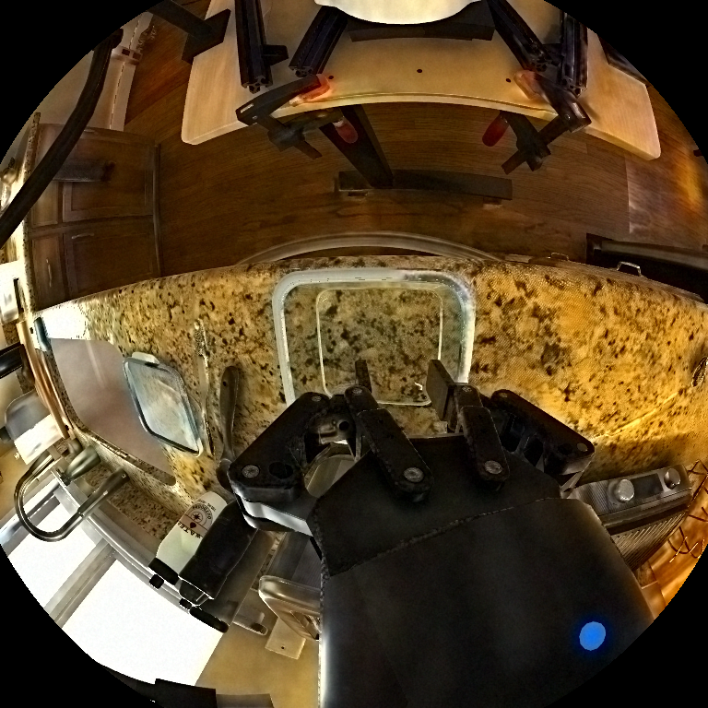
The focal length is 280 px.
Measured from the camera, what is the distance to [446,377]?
0.141 meters

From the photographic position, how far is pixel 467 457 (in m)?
0.085

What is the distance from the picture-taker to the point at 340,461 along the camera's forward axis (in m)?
0.299

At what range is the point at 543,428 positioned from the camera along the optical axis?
3.71 inches

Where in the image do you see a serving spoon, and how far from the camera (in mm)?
[229, 386], 315 mm

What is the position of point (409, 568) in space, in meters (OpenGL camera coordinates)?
(0.009, -0.034, -0.034)

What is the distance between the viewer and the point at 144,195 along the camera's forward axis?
40.72 inches

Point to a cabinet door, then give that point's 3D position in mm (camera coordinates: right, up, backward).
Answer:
(132, 149), at (-1184, 1090, -842)

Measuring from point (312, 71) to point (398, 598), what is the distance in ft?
1.305

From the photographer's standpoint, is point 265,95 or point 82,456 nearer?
point 265,95

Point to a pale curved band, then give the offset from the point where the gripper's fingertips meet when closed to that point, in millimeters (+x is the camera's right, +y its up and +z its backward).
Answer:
(317,244), offset (-75, 156, -173)

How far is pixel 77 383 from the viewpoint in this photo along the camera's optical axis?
2.372 ft

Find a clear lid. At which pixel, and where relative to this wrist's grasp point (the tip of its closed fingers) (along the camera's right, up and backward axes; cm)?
[154, 395], offset (-37.3, -5.9, -21.9)

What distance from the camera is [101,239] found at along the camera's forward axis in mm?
853

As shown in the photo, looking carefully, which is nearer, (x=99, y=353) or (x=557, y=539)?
(x=557, y=539)

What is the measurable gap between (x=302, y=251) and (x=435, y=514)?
355 mm

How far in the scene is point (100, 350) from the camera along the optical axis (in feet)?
2.612

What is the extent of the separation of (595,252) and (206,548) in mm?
1561

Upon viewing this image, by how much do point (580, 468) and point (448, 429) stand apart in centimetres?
6.9

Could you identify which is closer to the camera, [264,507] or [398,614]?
[398,614]

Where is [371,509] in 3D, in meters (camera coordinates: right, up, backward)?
(0.005, -0.042, -0.067)
